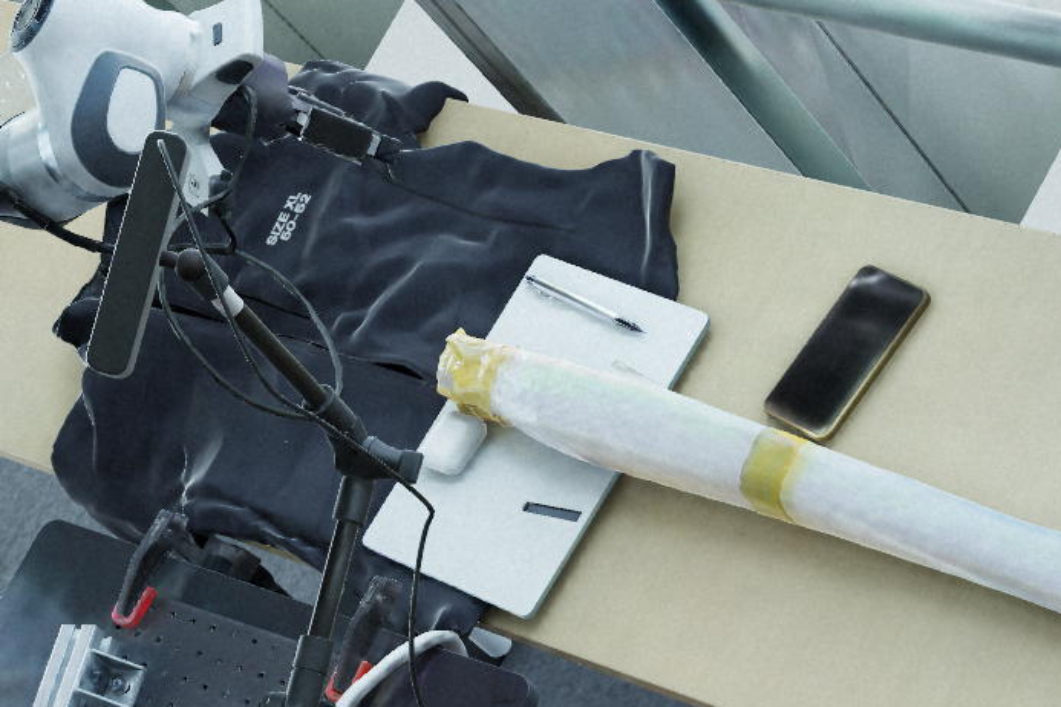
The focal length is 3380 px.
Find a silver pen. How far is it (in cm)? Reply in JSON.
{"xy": [528, 277], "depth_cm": 290.6}
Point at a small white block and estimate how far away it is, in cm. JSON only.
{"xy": [466, 432], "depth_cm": 284.4}
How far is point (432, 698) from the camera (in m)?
2.735
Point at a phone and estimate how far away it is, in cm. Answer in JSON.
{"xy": [850, 343], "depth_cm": 271.8}
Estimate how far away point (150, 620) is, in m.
2.916
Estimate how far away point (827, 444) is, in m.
2.696
